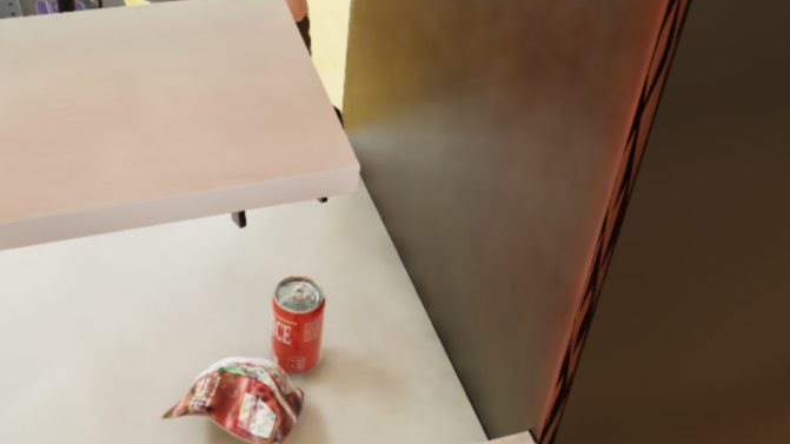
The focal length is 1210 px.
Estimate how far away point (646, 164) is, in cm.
93.7
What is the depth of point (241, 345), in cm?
135.8
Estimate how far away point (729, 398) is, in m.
1.258
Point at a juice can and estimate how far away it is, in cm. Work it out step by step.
Position in the image: (305, 350)
Edge pixels: (296, 373), (298, 275)
Span in pixels = sqrt((298 - 296)**2 + (373 - 275)**2) = 98 px
True span ~ 11.1 cm
Distance from the camera = focal length * true span / span in pixels = 1210 * 11.1 / 98 = 137.1 cm
